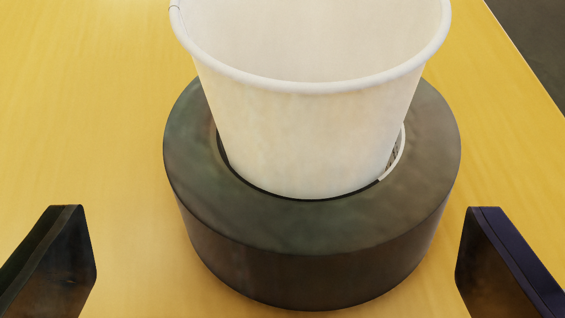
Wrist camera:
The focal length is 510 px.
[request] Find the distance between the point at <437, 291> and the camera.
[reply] 213 millimeters
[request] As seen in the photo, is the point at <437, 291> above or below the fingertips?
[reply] Below
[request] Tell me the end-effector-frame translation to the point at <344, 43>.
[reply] Right by 28 millimeters, up by 16 millimeters, forward by 106 millimeters
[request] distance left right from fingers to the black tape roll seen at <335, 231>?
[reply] Right by 20 millimeters
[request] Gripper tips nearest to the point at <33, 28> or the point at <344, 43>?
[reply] The point at <344, 43>
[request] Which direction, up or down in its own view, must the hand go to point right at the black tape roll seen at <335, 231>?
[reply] Down
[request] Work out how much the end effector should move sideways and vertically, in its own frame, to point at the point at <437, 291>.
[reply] Right by 66 millimeters, down by 74 millimeters
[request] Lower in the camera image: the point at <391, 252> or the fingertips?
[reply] The point at <391, 252>
